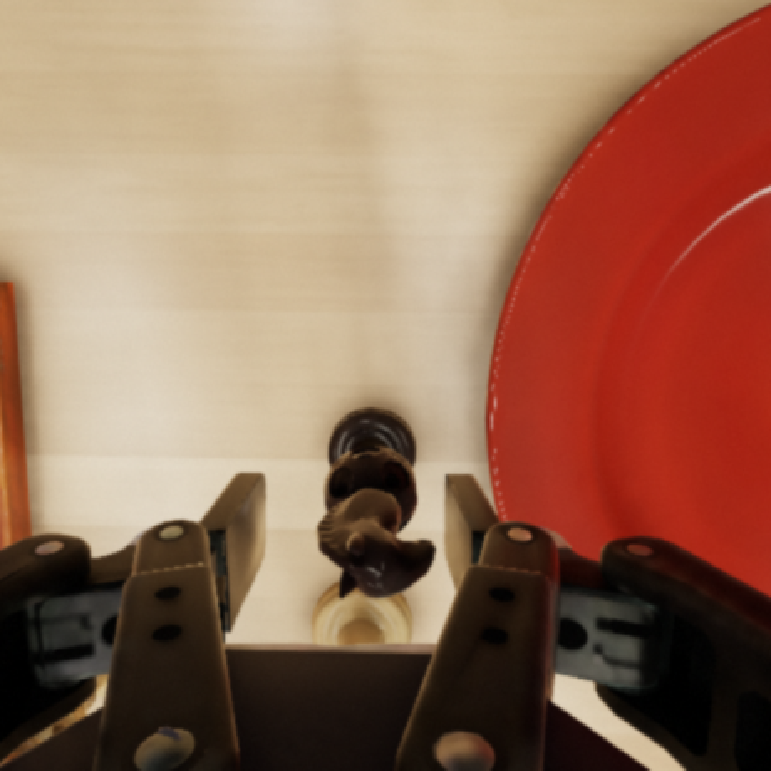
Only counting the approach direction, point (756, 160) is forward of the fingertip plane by 0.052 m.
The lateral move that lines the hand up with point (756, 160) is 0.125 m right.
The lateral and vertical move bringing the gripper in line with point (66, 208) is 0.100 m left and 0.081 m up.
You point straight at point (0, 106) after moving 0.120 m left and 0.114 m up.
